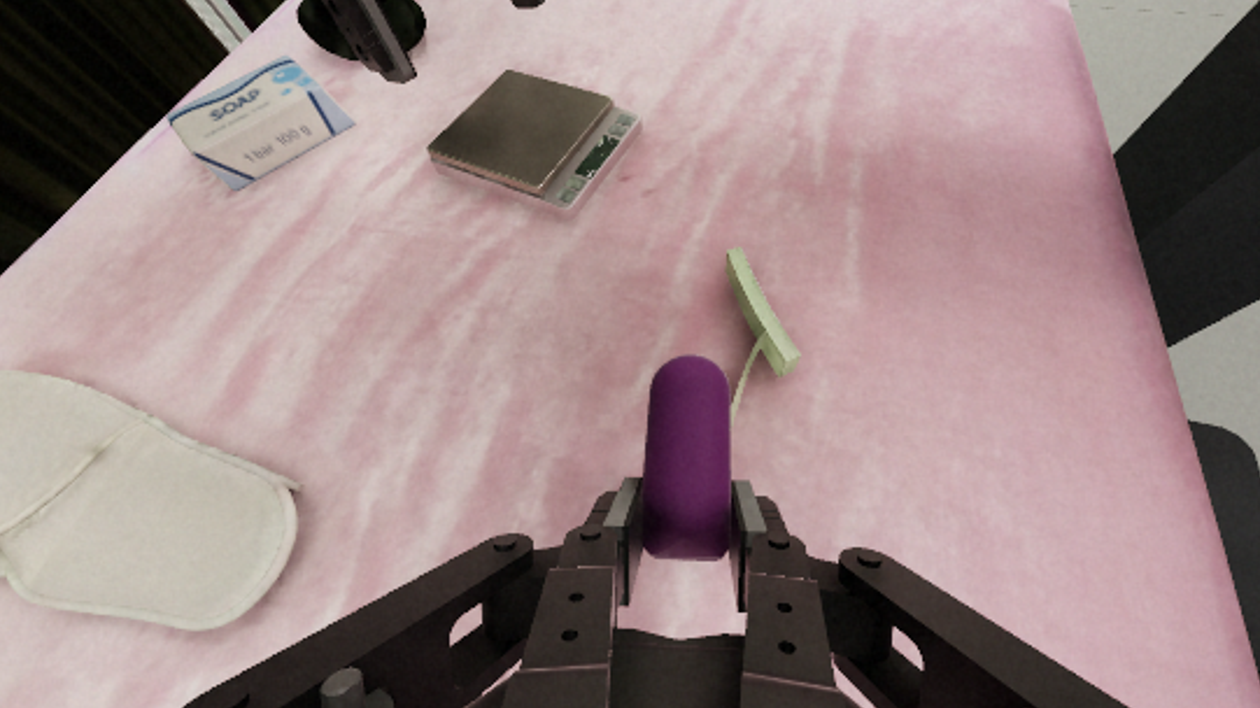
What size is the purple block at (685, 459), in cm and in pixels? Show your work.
Physical size ≈ 6.3 cm
Opposite edges: (685, 354), (685, 561)
Size in pixels = 561 − 354 = 207 px
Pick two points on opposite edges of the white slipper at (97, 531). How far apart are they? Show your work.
Physical size ≈ 10.9 cm
Opposite edges: (86, 612), (117, 400)
Size in pixels = √((117 − 86)² + (612 − 400)²) = 214 px
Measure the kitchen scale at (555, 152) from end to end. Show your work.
Physical size ≈ 11.9 cm
Opposite edges: (461, 112), (613, 167)
Size in pixels = √((613 − 461)² + (167 − 112)²) = 162 px
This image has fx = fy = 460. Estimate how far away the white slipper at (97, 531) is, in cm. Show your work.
Distance from the camera = focal length × physical size / size in pixels = 460 × 10.9 / 214 = 23.4 cm
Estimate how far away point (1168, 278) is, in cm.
46.0
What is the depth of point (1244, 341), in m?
1.046
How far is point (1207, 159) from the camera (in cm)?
38.5
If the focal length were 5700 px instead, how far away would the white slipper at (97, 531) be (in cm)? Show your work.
Distance from the camera = focal length × physical size / size in pixels = 5700 × 10.9 / 214 = 290.3 cm
